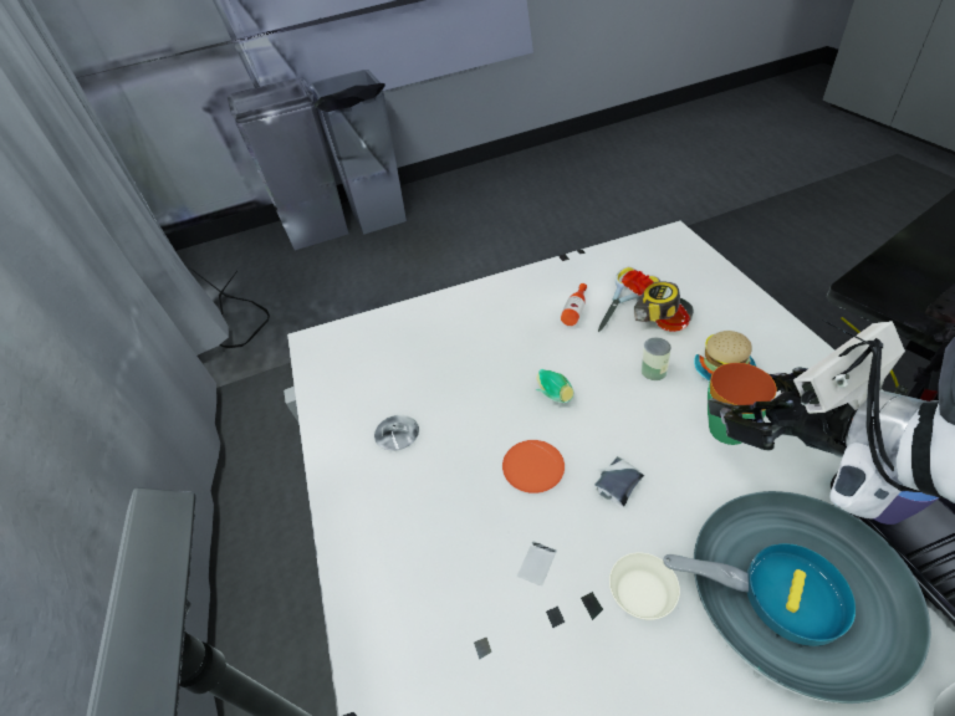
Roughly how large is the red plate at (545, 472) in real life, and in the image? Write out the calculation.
Actual size ≈ 9.4 cm
Opposite edges: (502, 466), (564, 466)
Size in pixels = 564 - 502 = 62 px
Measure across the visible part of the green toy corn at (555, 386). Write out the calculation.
Actual size ≈ 6.4 cm
Opposite edges: (537, 380), (574, 392)
Size in pixels = sqrt((574 - 537)^2 + (392 - 380)^2) = 39 px
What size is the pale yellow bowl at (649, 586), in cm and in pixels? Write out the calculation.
Actual size ≈ 7.9 cm
Opposite edges: (621, 608), (665, 565)
Size in pixels = sqrt((665 - 621)^2 + (608 - 565)^2) = 62 px
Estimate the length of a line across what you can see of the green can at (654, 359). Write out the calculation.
Actual size ≈ 7.3 cm
Opposite edges: (652, 380), (658, 338)
Size in pixels = sqrt((658 - 652)^2 + (380 - 338)^2) = 42 px
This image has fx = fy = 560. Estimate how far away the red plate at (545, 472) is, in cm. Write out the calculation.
Distance = focal length * actual size / size in pixels = 560 * 9.4 / 62 = 84.9 cm
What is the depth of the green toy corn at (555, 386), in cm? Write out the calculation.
Distance = focal length * actual size / size in pixels = 560 * 6.4 / 39 = 91.9 cm
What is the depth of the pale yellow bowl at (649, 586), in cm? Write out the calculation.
Distance = focal length * actual size / size in pixels = 560 * 7.9 / 62 = 71.4 cm
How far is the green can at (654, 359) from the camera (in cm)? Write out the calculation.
Distance = focal length * actual size / size in pixels = 560 * 7.3 / 42 = 97.3 cm
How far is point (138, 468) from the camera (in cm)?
133.9
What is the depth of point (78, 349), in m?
1.259
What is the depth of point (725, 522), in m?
0.750
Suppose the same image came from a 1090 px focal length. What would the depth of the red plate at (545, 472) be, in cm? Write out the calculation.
Distance = focal length * actual size / size in pixels = 1090 * 9.4 / 62 = 165.3 cm
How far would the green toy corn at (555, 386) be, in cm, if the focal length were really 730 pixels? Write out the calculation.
Distance = focal length * actual size / size in pixels = 730 * 6.4 / 39 = 119.8 cm
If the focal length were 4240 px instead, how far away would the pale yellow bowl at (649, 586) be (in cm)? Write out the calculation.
Distance = focal length * actual size / size in pixels = 4240 * 7.9 / 62 = 540.3 cm
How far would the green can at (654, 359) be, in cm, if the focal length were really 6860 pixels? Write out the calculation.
Distance = focal length * actual size / size in pixels = 6860 * 7.3 / 42 = 1192.3 cm
